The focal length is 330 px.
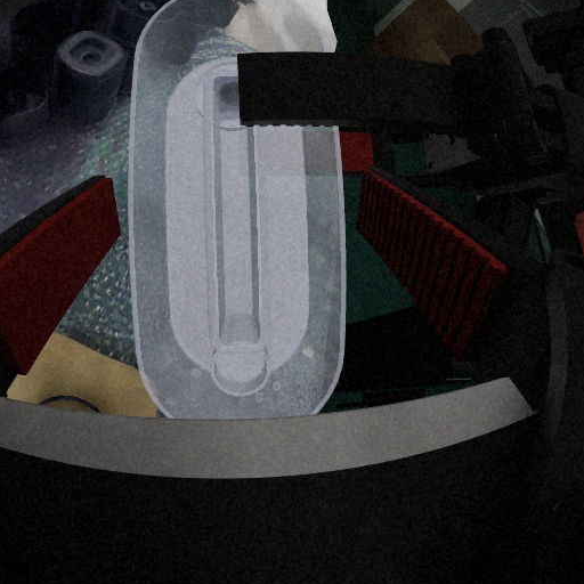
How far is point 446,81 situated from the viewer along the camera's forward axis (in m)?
0.09

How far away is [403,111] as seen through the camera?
86 mm

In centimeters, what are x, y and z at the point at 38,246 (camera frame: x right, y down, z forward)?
(-5.1, -0.8, 5.3)

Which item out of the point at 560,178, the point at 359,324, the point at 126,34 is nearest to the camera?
the point at 560,178

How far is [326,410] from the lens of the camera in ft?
4.47

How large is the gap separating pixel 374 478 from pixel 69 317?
326 millimetres

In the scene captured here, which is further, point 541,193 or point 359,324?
point 359,324

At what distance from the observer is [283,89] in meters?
0.08

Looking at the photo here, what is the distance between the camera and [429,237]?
0.230ft

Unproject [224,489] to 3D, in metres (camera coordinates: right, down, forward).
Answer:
(-0.004, 0.013, 0.019)

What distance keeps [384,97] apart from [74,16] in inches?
16.61

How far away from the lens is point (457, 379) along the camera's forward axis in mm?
584

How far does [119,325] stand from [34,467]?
31.7 cm

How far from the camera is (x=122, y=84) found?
0.34 metres

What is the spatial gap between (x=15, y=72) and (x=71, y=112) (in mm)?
96

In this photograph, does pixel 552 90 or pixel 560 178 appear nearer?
pixel 552 90

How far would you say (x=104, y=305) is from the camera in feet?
0.95

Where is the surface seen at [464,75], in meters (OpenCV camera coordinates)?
(0.061, -0.068, 0.085)

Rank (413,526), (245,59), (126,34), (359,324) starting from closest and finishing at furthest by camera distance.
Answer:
(413,526) < (245,59) < (126,34) < (359,324)

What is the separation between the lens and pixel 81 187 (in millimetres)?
79

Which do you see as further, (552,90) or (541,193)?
(541,193)

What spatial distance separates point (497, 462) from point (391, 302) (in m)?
1.86
